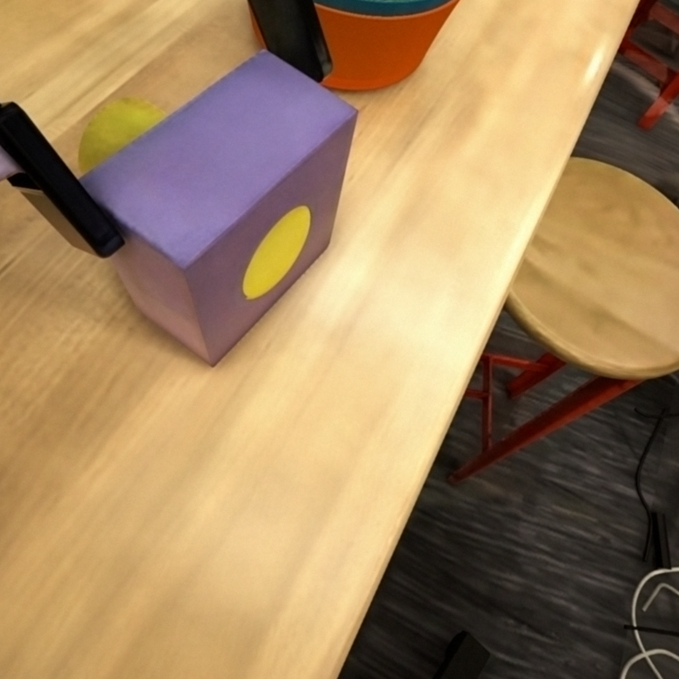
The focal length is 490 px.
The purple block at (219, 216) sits 124 mm from the camera.
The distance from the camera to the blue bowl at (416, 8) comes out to 206 mm.
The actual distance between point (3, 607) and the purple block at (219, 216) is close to 134 mm.
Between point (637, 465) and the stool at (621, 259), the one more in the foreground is the stool at (621, 259).
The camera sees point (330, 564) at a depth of 167 mm.
